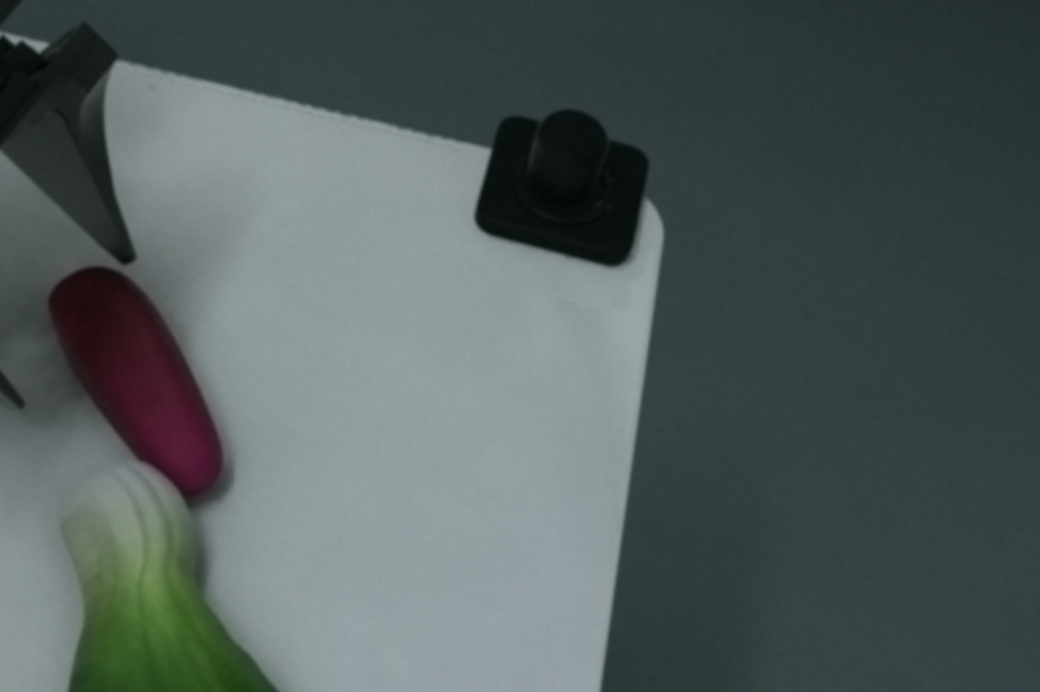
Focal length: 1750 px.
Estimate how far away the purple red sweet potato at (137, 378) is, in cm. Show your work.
Physical size ≈ 10.9 cm
Edges: (73, 271), (206, 492)
Size in pixels = √((206 − 73)² + (492 − 271)²) = 258 px
Distance = focal length × physical size / size in pixels = 1750 × 10.9 / 258 = 73.9 cm
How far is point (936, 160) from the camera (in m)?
2.03
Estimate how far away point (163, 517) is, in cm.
66.3
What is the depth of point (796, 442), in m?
1.75
